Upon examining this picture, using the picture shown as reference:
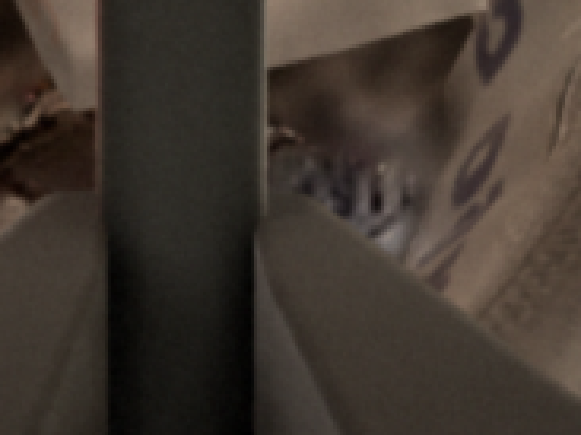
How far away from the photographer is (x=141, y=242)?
75 mm

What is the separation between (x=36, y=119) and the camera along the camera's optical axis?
240mm

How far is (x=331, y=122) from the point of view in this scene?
9.61 inches

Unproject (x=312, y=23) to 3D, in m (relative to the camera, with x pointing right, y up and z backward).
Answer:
(0.002, 0.019, -0.189)

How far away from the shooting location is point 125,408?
0.250 feet

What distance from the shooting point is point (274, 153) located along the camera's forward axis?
238 mm

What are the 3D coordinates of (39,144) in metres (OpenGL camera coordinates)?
(-0.031, 0.009, -0.240)

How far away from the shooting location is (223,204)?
75 mm

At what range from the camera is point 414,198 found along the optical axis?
0.24 metres

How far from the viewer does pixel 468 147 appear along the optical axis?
21.8cm

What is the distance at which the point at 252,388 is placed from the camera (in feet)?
0.25
